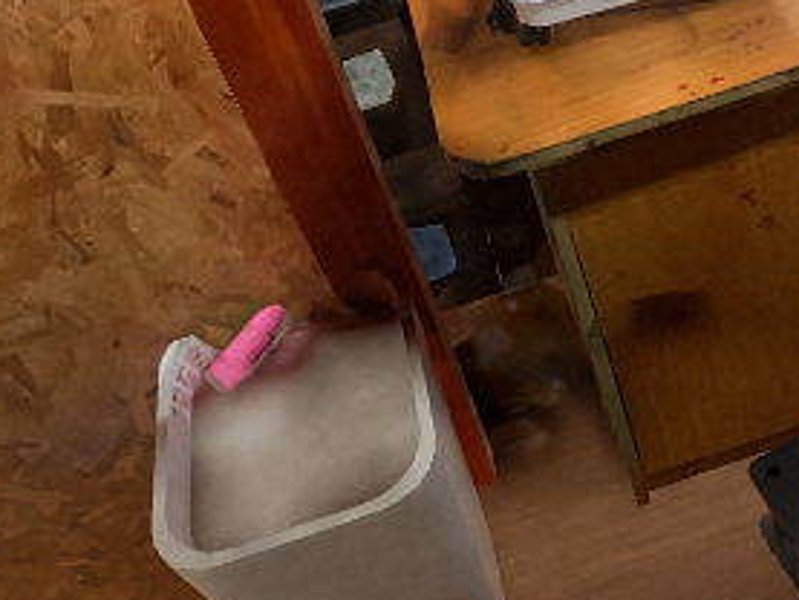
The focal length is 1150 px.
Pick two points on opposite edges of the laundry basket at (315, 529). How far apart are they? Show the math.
True span ≈ 29.1 cm
Edge pixels: (173, 568), (466, 470)
Apparent span = sqrt((466 - 173)^2 + (568 - 470)^2) = 309 px
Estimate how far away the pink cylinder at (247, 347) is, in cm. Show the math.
True span ≈ 10.3 cm
Edge pixels: (215, 386), (282, 307)
Apparent span = sqrt((282 - 215)^2 + (386 - 307)^2) = 104 px
Depth = focal length * true span / apparent span = 1150 * 10.3 / 104 = 113.9 cm
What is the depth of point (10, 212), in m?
1.037
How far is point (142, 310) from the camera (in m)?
1.148
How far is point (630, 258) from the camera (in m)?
1.149
